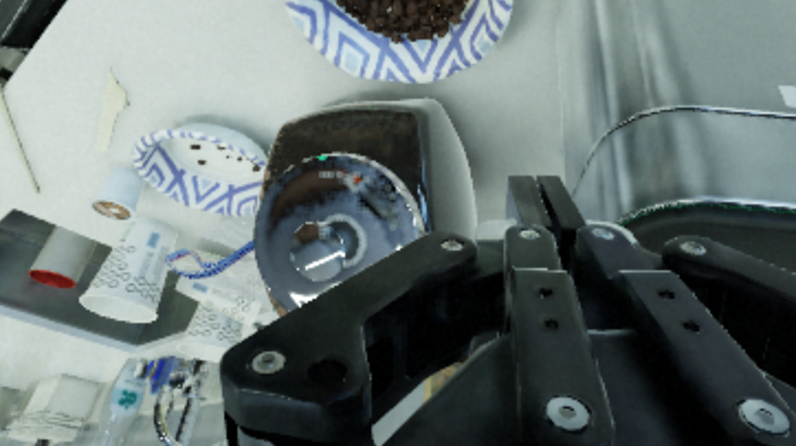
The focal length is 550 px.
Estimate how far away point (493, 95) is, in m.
0.481
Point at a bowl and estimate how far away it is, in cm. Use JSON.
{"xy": [185, 174], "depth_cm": 60.2}
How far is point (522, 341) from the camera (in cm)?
8.4
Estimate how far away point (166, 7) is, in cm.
43.1
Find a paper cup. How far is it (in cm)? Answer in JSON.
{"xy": [115, 295], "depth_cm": 64.5}
